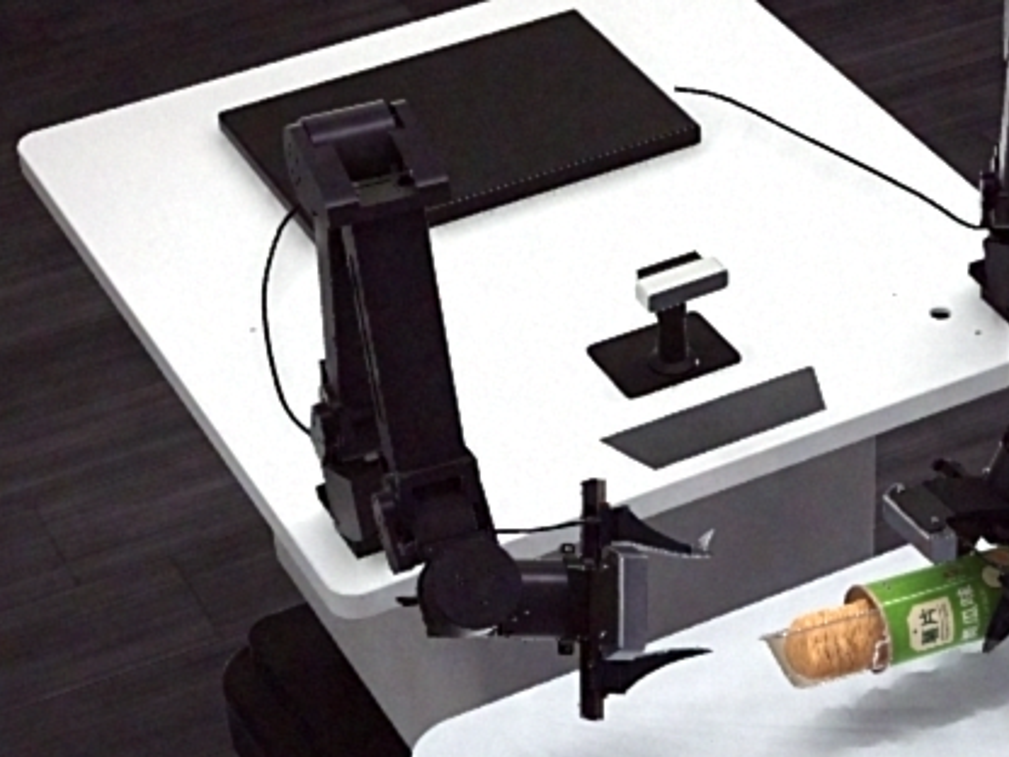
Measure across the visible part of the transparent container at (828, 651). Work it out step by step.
Real size ≈ 5.2 cm
Opposite edges: (816, 613), (836, 681)
Size in pixels = √((836 − 816)² + (681 − 613)²) = 71 px
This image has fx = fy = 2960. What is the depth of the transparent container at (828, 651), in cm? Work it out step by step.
Depth = focal length × real size ÷ size in pixels = 2960 × 5.2 ÷ 71 = 216.8 cm
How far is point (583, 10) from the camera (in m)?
2.95
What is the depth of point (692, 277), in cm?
239.2
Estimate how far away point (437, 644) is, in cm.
264.9
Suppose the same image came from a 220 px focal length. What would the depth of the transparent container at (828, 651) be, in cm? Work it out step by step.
Depth = focal length × real size ÷ size in pixels = 220 × 5.2 ÷ 71 = 16.1 cm
